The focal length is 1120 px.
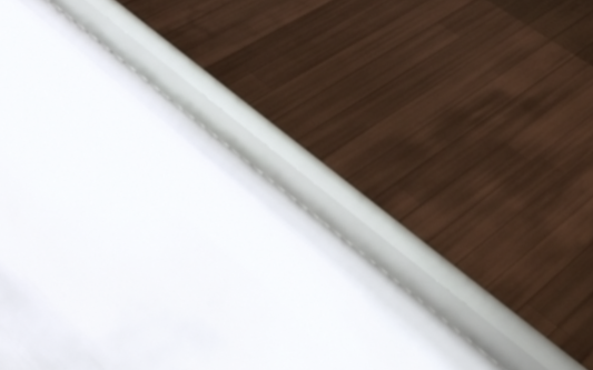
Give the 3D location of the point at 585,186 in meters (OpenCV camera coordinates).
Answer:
(0.494, -0.001, 2.019)

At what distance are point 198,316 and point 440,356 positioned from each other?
5.49 inches

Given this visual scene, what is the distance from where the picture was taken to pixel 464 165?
1993mm

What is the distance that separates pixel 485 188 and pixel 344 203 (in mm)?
1405

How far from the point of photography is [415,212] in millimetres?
1888

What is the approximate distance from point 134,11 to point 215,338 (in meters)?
1.587

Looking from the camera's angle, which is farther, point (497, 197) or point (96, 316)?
point (497, 197)

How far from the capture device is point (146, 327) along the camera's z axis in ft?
2.072

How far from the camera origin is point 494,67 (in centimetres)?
220.2

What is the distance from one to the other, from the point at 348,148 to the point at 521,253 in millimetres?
330

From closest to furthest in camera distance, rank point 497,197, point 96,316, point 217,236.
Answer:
1. point 217,236
2. point 96,316
3. point 497,197

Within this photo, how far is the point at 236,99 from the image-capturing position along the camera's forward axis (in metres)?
0.631

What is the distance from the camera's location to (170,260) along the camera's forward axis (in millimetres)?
590

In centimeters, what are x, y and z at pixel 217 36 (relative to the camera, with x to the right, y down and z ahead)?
(-14.8, -28.2, 210.0)

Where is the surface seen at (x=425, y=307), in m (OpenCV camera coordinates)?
(0.059, 0.056, 0.536)

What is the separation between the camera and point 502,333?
553 millimetres

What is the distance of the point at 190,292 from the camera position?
1.935 feet

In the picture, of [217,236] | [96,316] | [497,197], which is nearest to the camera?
[217,236]

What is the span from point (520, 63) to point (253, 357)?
68.48 inches

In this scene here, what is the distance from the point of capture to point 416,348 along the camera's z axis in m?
0.515

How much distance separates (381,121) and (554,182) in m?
0.311

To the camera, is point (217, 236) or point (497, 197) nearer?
point (217, 236)
